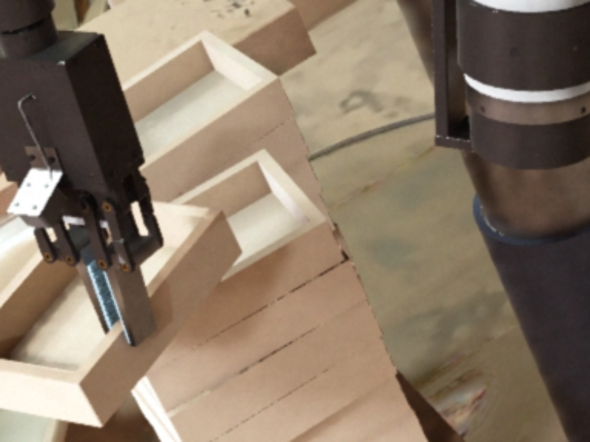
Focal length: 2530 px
i need the depth for the spot at pixel column 217, row 277
Answer in cm. Return JSON. -> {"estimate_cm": 175}
i need the depth for the spot at pixel column 199, row 193
Answer in cm. Return JSON. -> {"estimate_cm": 197}
i need the depth for the spot at pixel column 40, row 285
Answer in cm. Return JSON. -> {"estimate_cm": 178}
i need the depth for the spot at pixel column 54, row 287
Answer in cm. Return JSON. -> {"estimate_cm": 180}
i need the depth for the spot at pixel column 479, row 20
Answer in cm. Return JSON. -> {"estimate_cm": 136}
